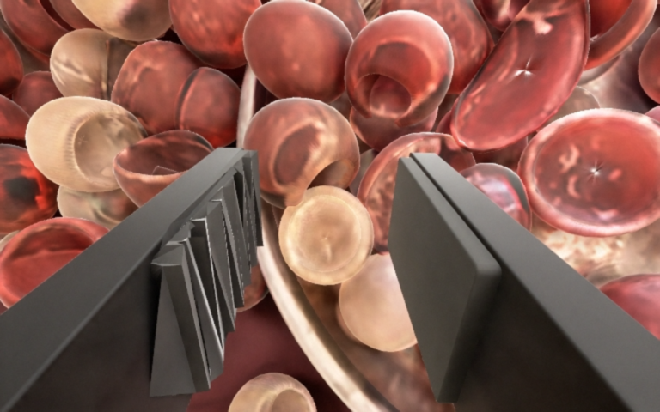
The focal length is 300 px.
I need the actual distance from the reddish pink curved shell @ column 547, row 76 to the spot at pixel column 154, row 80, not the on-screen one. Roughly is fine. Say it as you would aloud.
thirteen centimetres
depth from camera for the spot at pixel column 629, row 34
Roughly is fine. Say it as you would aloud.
ten centimetres
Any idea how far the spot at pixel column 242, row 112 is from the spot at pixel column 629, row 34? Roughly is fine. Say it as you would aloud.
thirteen centimetres
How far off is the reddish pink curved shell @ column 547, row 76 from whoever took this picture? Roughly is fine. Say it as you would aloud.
ten centimetres
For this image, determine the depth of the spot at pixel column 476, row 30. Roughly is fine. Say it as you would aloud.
eleven centimetres
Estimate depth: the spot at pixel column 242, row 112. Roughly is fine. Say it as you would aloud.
eleven centimetres
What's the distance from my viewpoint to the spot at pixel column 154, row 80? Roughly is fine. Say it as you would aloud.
ten centimetres
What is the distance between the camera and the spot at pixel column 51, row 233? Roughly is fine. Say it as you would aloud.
ten centimetres
